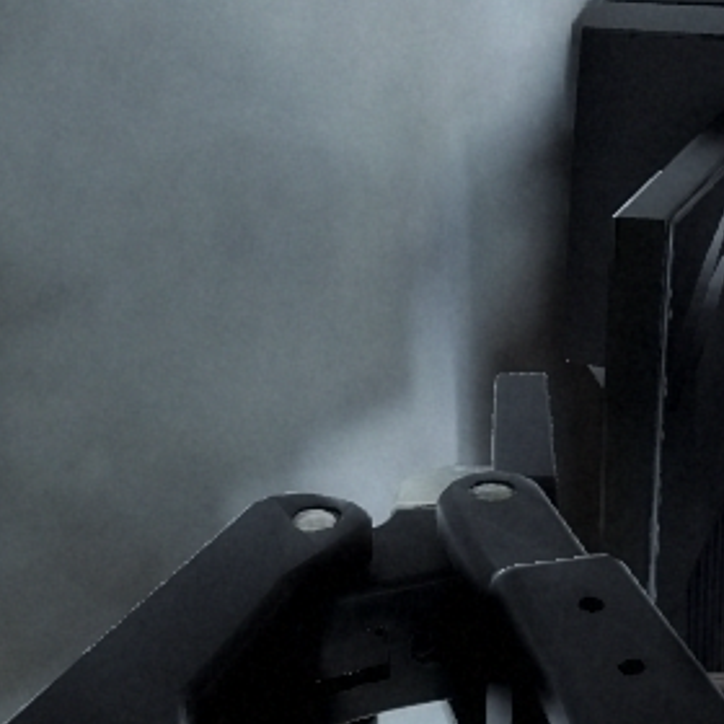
Going by depth from the camera, is the point at (327, 699) the nearer one relative to the point at (81, 686)? Yes or no?
=> No.
What depth would a depth sensor at the camera report for the point at (660, 458)? Use inches.
=> Approx. 6.9 inches.
Estimate the distance from the camera to the point at (570, 670). Use inches.
=> Approx. 3.4 inches.
Estimate depth: the point at (681, 81). Use inches.
=> Approx. 8.5 inches.
How far does the point at (624, 252) lie from the point of view of this shot? Use inches.
=> Approx. 6.5 inches.
I want to know how far the point at (458, 518) is from the camera. Use inches.
=> Approx. 4.6 inches.
I'm wondering how far the point at (570, 670) is from the point at (458, 518). Use inches.
=> Approx. 1.3 inches.
Find the distance between the point at (624, 252) and the point at (327, 699). Use inches.
=> Approx. 3.1 inches.
